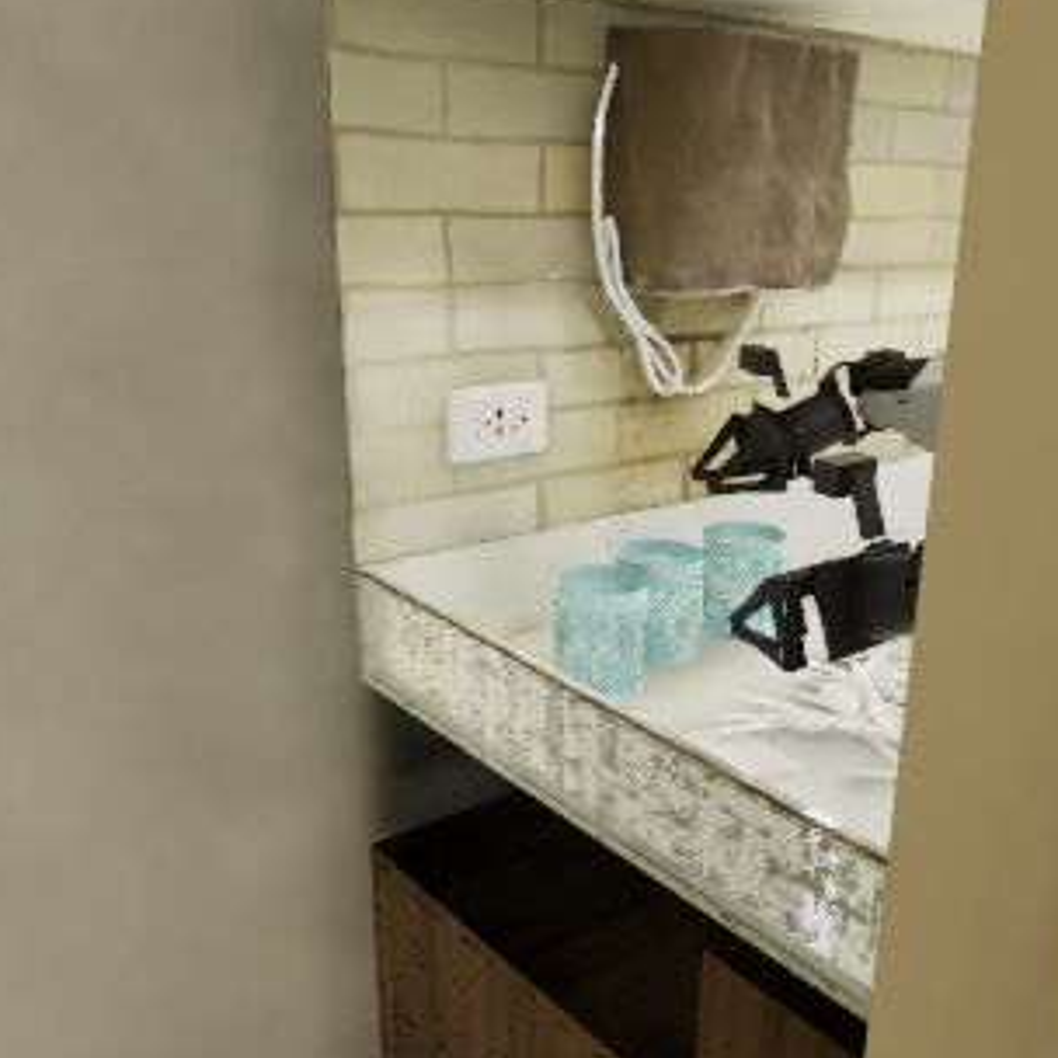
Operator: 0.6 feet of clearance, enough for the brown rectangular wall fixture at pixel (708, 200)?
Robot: nope
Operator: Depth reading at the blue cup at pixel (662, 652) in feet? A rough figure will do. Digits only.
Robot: 4
